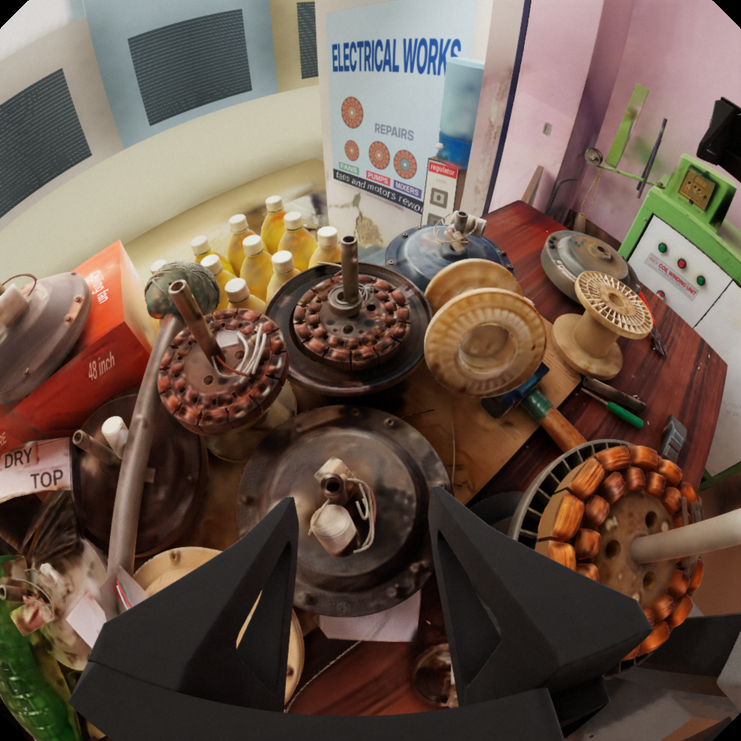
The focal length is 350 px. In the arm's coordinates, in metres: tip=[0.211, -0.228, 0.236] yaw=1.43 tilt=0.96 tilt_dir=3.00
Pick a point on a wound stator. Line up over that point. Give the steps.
Wound stator: pixel (371, 309)
Spot straight below the gripper: (365, 543)
Offset right in the image ≈ 0.014 m
Offset up in the image ≈ 0.233 m
Image right, in the arm's axes = (cos(yaw), sin(yaw)) = (cos(1.43), sin(1.43)) = (0.140, 0.990)
Image up, in the arm's axes = (-sin(yaw), cos(yaw)) = (-0.990, 0.140)
Move = offset right × image right + offset up × image up = 0.014 × (0.140, 0.990) + 0.233 × (-0.990, 0.140) = (-0.229, 0.046) m
New position = tip + move = (0.211, -0.228) + (-0.229, 0.046) = (-0.018, -0.182) m
Distance to move = √((-0.229)² + 0.046²) = 0.234 m
Already lined up (within 0.02 m)? 0.234 ≥ 0.02, so no
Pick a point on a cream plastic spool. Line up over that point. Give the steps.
Cream plastic spool: pixel (496, 341)
Spot straight below the gripper: (365, 543)
Offset right in the image ≈ 0.142 m
Offset up in the image ≈ 0.186 m
Image right, in the arm's axes = (cos(yaw), sin(yaw)) = (cos(1.43), sin(1.43)) = (0.140, 0.990)
Image up, in the arm's axes = (-sin(yaw), cos(yaw)) = (-0.990, 0.140)
Move = offset right × image right + offset up × image up = 0.142 × (0.140, 0.990) + 0.186 × (-0.990, 0.140) = (-0.164, 0.167) m
New position = tip + move = (0.211, -0.228) + (-0.164, 0.167) = (0.047, -0.061) m
Distance to move = √((-0.164)² + 0.167²) = 0.234 m
Already lined up (within 0.02 m)? 0.234 ≥ 0.02, so no
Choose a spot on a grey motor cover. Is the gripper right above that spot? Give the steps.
Grey motor cover: pixel (56, 309)
Spot straight below the gripper: (365, 543)
Offset right in the image ≈ -0.318 m
Offset up in the image ≈ 0.182 m
Image right, in the arm's axes = (cos(yaw), sin(yaw)) = (cos(1.43), sin(1.43)) = (0.140, 0.990)
Image up, in the arm's axes = (-sin(yaw), cos(yaw)) = (-0.990, 0.140)
Move = offset right × image right + offset up × image up = -0.318 × (0.140, 0.990) + 0.182 × (-0.990, 0.140) = (-0.225, -0.289) m
New position = tip + move = (0.211, -0.228) + (-0.225, -0.289) = (-0.014, -0.517) m
Distance to move = √((-0.225)² + (-0.289)²) = 0.366 m
Lined up (within 0.02 m)? 0.366 ≥ 0.02, so no
